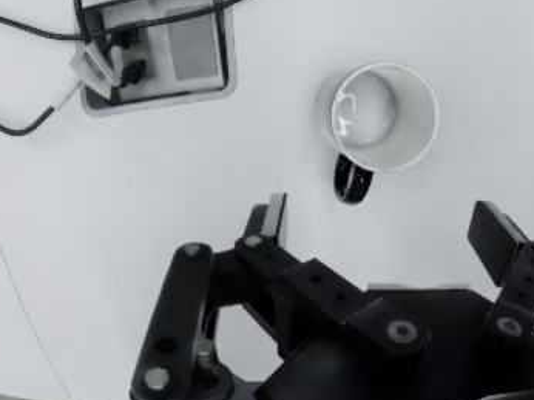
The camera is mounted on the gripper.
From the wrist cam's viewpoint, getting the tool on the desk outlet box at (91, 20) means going up.
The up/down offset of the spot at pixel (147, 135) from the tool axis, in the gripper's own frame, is 15mm down.
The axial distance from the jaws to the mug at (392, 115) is 191mm.
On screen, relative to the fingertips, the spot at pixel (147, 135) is higher.
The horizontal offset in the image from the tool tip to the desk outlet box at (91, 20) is 256mm left.
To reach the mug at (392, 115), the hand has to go right.
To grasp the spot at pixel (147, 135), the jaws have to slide left.
